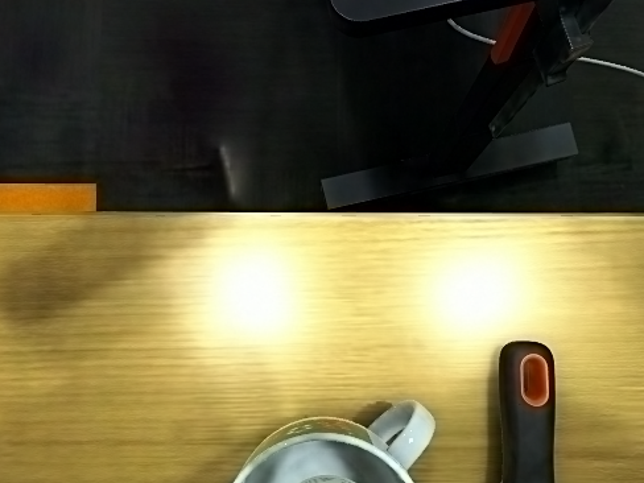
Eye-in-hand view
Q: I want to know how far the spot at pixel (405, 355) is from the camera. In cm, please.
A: Approx. 32.1 cm.
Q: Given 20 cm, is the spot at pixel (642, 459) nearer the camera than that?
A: Nope.
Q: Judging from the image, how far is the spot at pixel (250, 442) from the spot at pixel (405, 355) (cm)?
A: Approx. 13.5 cm.
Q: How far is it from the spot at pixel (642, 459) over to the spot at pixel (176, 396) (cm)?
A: Approx. 35.7 cm.
